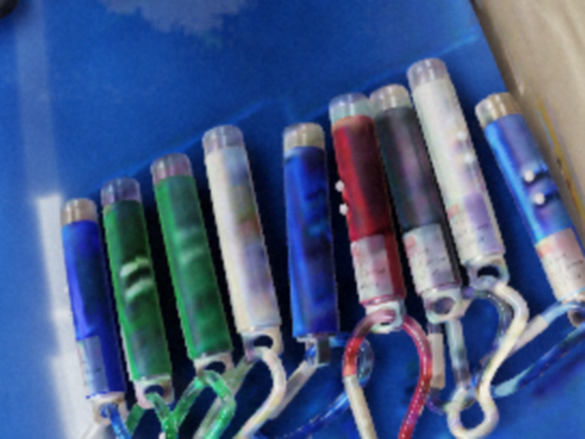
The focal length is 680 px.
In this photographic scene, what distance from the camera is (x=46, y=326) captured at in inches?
8.38

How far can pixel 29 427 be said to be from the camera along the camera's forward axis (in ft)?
0.672

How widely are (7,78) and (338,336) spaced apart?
16.1 centimetres

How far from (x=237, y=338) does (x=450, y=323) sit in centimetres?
6.2

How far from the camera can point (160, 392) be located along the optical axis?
0.199 m

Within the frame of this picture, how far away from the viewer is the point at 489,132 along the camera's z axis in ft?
0.623

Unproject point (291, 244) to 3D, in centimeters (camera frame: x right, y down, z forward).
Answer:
(0.0, 0.7, 19.2)

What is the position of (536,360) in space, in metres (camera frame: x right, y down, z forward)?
(0.068, 0.039, 0.179)

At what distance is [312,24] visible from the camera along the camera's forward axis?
0.729 ft

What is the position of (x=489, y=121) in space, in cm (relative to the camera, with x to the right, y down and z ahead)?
(5.6, -2.9, 19.0)

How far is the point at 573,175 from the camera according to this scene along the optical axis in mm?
178

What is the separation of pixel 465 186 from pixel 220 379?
8.6cm

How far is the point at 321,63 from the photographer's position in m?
0.217

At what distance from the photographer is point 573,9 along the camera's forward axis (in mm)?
150

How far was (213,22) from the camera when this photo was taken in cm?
23.1
